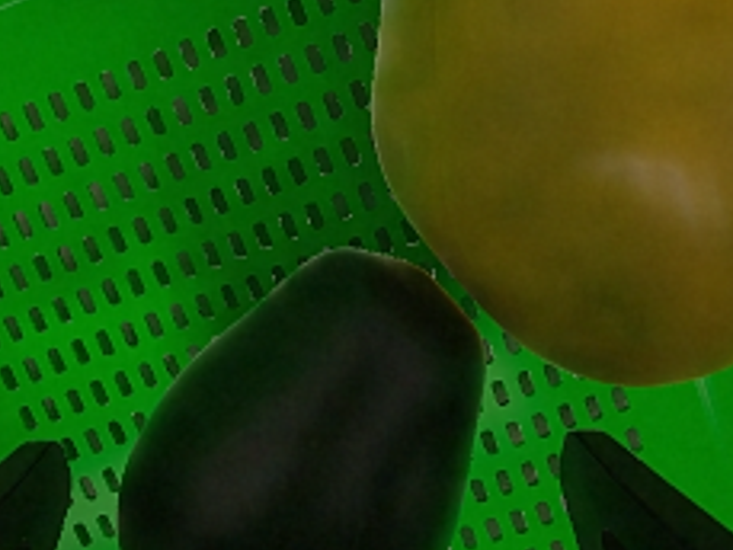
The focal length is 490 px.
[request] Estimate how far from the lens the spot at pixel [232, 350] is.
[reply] 89 mm from the camera.
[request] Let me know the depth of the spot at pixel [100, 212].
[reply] Looks like 110 mm.
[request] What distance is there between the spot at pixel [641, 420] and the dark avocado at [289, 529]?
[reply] That's roughly 102 mm.
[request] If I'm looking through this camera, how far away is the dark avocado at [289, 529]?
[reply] Depth: 77 mm.
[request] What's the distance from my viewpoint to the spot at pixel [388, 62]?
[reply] Somewhere near 75 mm.
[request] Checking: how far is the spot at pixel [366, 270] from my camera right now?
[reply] Depth: 88 mm.
